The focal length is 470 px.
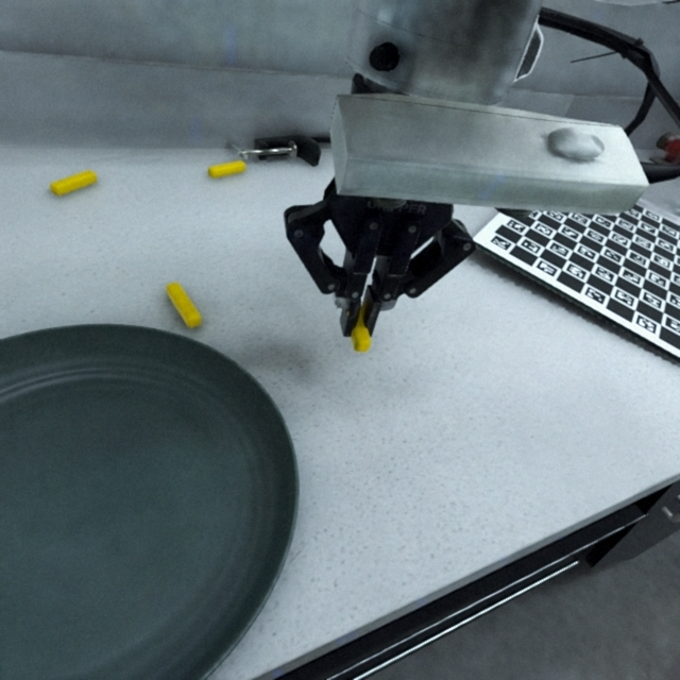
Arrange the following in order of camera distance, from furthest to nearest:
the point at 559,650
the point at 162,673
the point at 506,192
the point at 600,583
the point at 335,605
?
the point at 600,583, the point at 559,650, the point at 335,605, the point at 162,673, the point at 506,192

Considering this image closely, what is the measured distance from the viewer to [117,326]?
342mm

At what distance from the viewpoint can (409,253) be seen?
0.308 metres

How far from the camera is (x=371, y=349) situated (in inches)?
16.92

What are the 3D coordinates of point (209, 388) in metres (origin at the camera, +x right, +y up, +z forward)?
(-0.095, -0.035, 0.346)

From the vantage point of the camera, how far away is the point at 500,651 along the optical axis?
1065 mm

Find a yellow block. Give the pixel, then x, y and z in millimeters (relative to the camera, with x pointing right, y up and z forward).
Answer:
[66,185], at (-296, 167, 514)

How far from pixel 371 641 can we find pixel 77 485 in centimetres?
21.4

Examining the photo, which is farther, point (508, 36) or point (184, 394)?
point (184, 394)

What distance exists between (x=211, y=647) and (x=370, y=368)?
0.238 m

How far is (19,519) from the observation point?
26.5cm

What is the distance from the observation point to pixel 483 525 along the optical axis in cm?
32.3

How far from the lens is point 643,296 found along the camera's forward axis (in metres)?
0.561

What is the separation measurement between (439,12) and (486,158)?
0.067 metres

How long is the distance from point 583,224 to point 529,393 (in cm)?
35.8

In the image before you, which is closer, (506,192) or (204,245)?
(506,192)

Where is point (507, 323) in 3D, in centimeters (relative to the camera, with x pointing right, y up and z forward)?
(17.5, 1.7, 49.6)

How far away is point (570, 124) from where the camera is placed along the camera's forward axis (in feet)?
0.682
